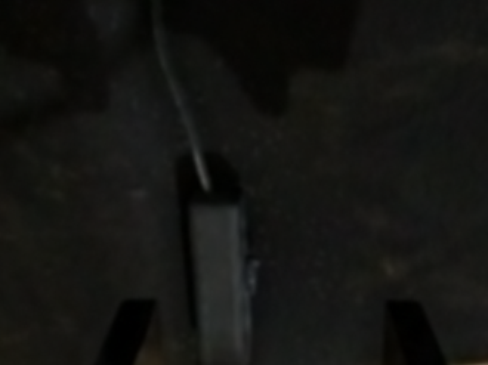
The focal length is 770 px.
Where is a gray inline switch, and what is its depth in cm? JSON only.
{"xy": [229, 318], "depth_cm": 23.2}
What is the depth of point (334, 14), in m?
0.212
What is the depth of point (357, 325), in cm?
25.2
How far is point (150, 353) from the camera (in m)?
0.135
